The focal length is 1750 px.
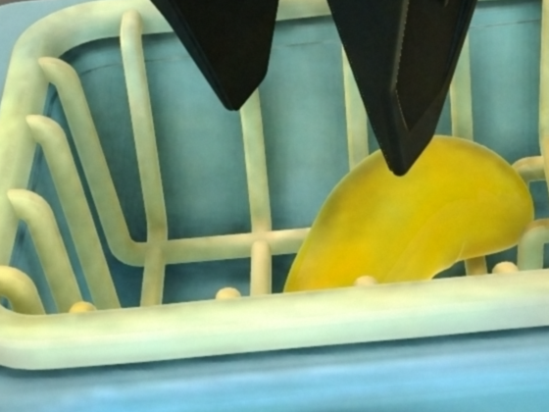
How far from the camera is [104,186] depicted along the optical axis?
0.410 m

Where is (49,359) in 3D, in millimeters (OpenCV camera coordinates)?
(-40, 27, 308)

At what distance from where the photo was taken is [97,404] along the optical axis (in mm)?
305

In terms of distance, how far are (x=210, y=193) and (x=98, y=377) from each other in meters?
0.129

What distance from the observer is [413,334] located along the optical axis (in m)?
0.305

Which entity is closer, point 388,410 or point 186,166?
point 388,410

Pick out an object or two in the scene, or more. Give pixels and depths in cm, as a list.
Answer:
- yellow dish rack (229,330): 30.5 cm

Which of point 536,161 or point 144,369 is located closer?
point 144,369

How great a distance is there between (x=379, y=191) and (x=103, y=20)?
8.2 centimetres

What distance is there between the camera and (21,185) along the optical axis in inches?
14.01

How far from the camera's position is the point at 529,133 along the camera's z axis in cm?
42.4

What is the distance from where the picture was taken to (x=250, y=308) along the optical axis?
30.6 cm

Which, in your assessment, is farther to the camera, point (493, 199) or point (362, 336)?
point (493, 199)

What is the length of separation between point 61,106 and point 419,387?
0.466ft

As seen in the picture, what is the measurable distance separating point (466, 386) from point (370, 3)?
68 millimetres

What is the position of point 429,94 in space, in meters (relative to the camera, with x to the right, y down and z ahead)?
(0.031, -0.022, 0.344)

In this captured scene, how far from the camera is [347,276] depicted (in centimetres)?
36.4

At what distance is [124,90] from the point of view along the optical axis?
1.377ft
